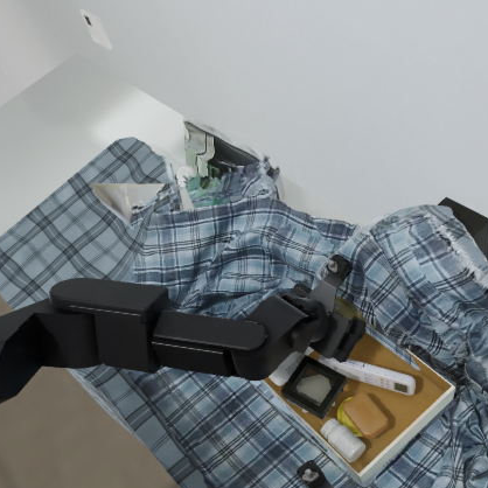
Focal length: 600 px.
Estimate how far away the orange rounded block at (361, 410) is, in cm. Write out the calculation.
Physical span ≈ 6.2 cm
Edge pixels: (351, 398), (379, 432)
Apparent span = √((379 − 351)² + (432 − 398)²) = 44 px
Distance from the camera = focal length × physical span ÷ apparent span = 600 × 6.2 ÷ 44 = 84.5 cm
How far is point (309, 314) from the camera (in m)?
0.816
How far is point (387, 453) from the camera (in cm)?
81.6
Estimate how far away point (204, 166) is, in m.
1.202
